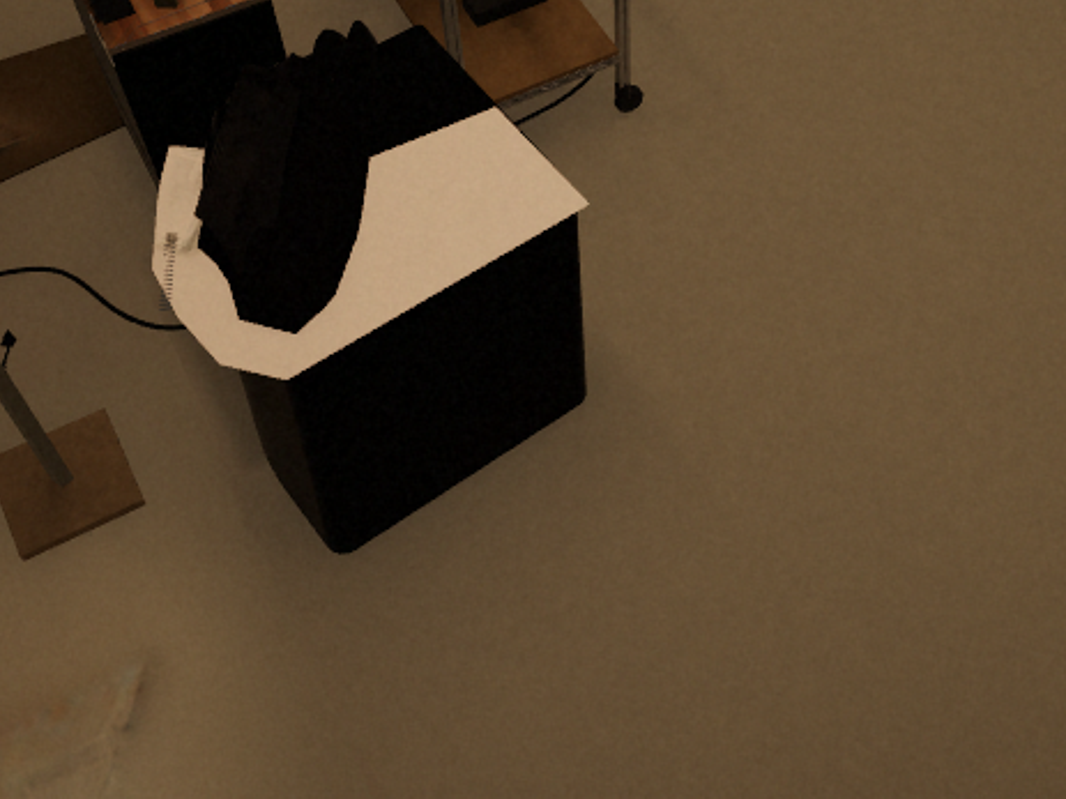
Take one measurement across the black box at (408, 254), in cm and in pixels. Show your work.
True span ≈ 47.9 cm
Edges: (233, 368), (549, 163)
Apparent span = √((549 − 233)² + (368 − 163)²) = 377 px
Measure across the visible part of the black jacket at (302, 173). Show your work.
True span ≈ 21.8 cm
Edges: (202, 158), (365, 183)
Apparent span = √((365 − 202)² + (183 − 158)²) = 165 px
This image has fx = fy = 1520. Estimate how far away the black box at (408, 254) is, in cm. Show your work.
Distance = focal length × true span ÷ apparent span = 1520 × 47.9 ÷ 377 = 193.1 cm
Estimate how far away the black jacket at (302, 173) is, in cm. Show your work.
Distance = focal length × true span ÷ apparent span = 1520 × 21.8 ÷ 165 = 200.8 cm
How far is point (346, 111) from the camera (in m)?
2.02
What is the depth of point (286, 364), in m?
1.81
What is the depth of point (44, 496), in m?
2.21
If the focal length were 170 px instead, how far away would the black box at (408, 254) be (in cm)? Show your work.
Distance = focal length × true span ÷ apparent span = 170 × 47.9 ÷ 377 = 21.6 cm
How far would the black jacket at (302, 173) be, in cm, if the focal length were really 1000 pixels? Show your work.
Distance = focal length × true span ÷ apparent span = 1000 × 21.8 ÷ 165 = 132.1 cm
